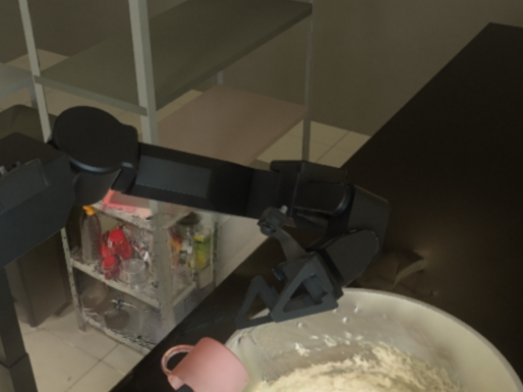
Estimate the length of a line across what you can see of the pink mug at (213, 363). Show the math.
Real size ~ 6.3 cm
Opposite edges: (190, 387), (228, 349)
Size in the image = sqrt((228 - 190)**2 + (387 - 349)**2) = 54 px
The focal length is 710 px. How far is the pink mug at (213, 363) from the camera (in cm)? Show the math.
Distance from the camera = focal length * real size / size in the image = 710 * 6.3 / 54 = 82.8 cm
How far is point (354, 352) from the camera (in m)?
1.163
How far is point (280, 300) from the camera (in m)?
0.830
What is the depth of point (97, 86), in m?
1.936
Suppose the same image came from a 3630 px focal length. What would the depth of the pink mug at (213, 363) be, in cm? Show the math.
Distance from the camera = focal length * real size / size in the image = 3630 * 6.3 / 54 = 423.5 cm
